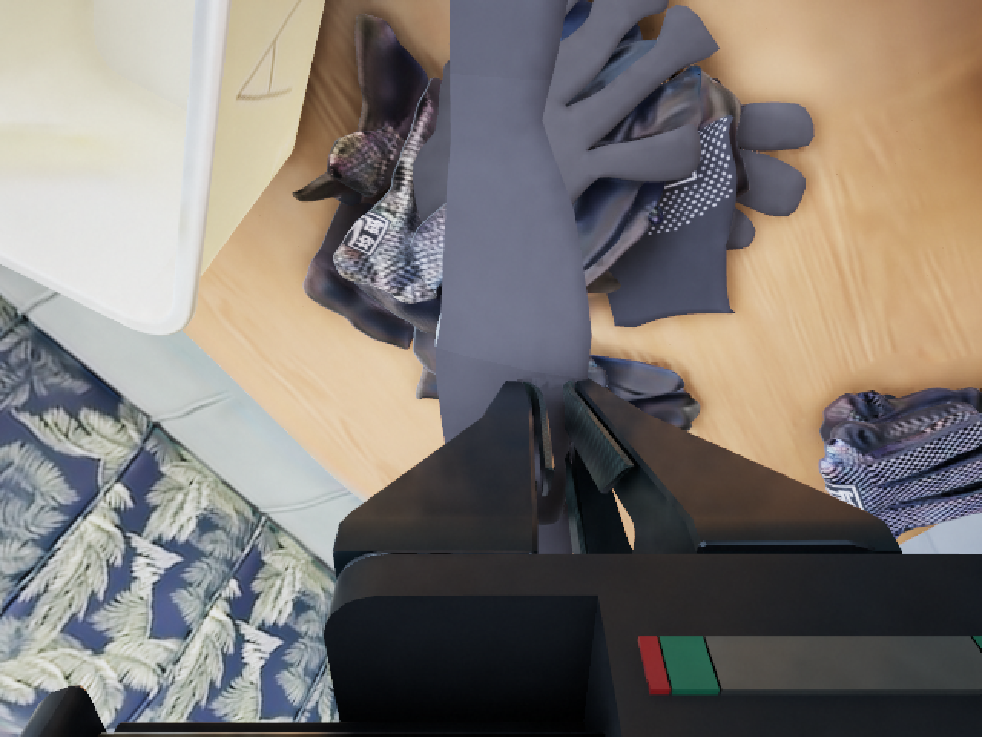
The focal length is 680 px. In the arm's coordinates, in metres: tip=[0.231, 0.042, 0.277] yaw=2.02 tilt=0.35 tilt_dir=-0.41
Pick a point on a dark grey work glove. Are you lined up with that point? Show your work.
Dark grey work glove: at (603, 19)
Going straight down, the gripper lands at: (656, 48)
Offset right in the image ≈ -0.025 m
Offset up in the image ≈ 0.011 m
Image right, in the arm's axes = (cos(yaw), sin(yaw)) = (cos(2.02), sin(2.02)) = (-0.434, 0.901)
Image up, in the arm's axes = (-sin(yaw), cos(yaw)) = (-0.901, -0.434)
Move = offset right × image right + offset up × image up = -0.025 × (-0.434, 0.901) + 0.011 × (-0.901, -0.434) = (0.001, -0.027) m
Target = tip + move = (0.231, 0.042) + (0.001, -0.027) = (0.232, 0.015) m
Length of the move = √(0.001² + (-0.027)²) = 0.027 m
Lined up (within 0.02 m)? 0.027 ≥ 0.02, so no
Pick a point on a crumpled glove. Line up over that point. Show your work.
Crumpled glove: at (402, 249)
Going straight down, the gripper lands at: (656, 48)
Offset right in the image ≈ -0.117 m
Offset up in the image ≈ -0.103 m
Image right, in the arm's axes = (cos(yaw), sin(yaw)) = (cos(2.02), sin(2.02)) = (-0.434, 0.901)
Image up, in the arm's axes = (-sin(yaw), cos(yaw)) = (-0.901, -0.434)
Move = offset right × image right + offset up × image up = -0.117 × (-0.434, 0.901) + (-0.103) × (-0.901, -0.434) = (0.144, -0.061) m
Target = tip + move = (0.231, 0.042) + (0.144, -0.061) = (0.375, -0.019) m
Length of the move = √(0.144² + (-0.061)²) = 0.156 m
Lined up to begin with (within 0.02 m)? 0.156 ≥ 0.02, so no
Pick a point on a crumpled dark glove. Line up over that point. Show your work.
Crumpled dark glove: at (639, 218)
Going straight down, the gripper lands at: (656, 48)
Offset right in the image ≈ 0.005 m, after correcting for the viewing angle (in raw pixels, the point is left of the landing spot)
Offset up in the image ≈ -0.081 m
Image right, in the arm's axes = (cos(yaw), sin(yaw)) = (cos(2.02), sin(2.02)) = (-0.434, 0.901)
Image up, in the arm's axes = (-sin(yaw), cos(yaw)) = (-0.901, -0.434)
Move = offset right × image right + offset up × image up = 0.005 × (-0.434, 0.901) + (-0.081) × (-0.901, -0.434) = (0.071, 0.040) m
Target = tip + move = (0.231, 0.042) + (0.071, 0.040) = (0.302, 0.082) m
Length of the move = √(0.071² + 0.040²) = 0.081 m
Lined up to begin with (within 0.02 m)? 0.081 ≥ 0.02, so no
